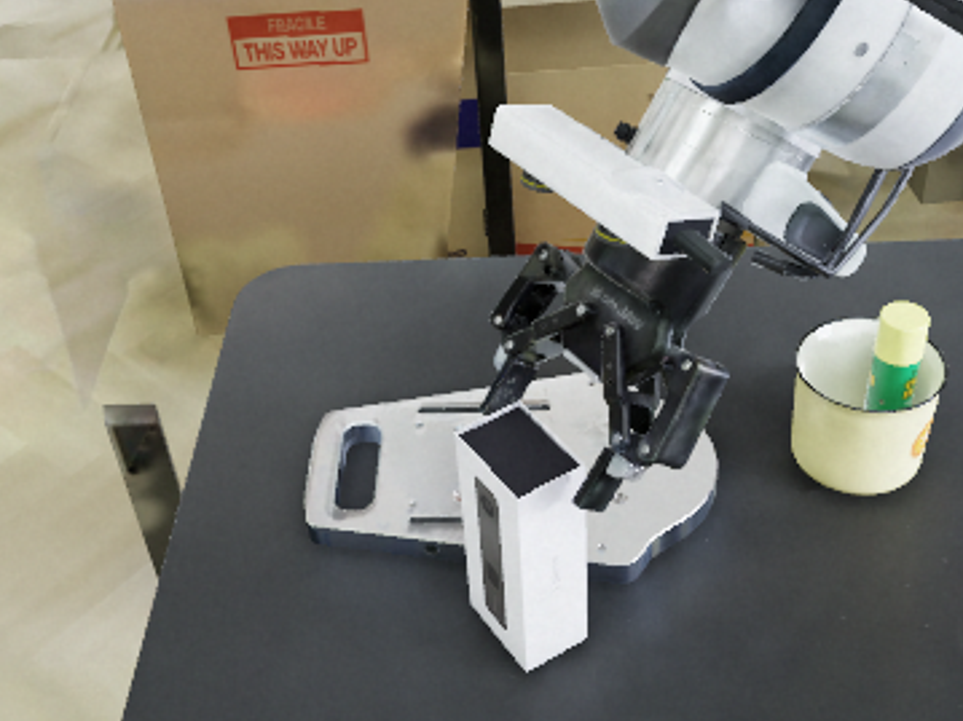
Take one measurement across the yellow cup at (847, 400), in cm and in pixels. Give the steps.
Actual size ≈ 8.8 cm
Endpoints: (796, 383), (930, 428)
Size in pixels = √((930 − 796)² + (428 − 383)²) = 141 px
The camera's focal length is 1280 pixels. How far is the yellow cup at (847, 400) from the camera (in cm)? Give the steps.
Depth = focal length × actual size ÷ size in pixels = 1280 × 8.8 ÷ 141 = 79.9 cm
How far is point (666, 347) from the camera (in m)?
0.657
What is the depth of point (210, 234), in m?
2.105
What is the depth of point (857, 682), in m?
0.754
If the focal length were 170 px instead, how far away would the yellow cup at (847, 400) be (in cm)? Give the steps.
Depth = focal length × actual size ÷ size in pixels = 170 × 8.8 ÷ 141 = 10.6 cm
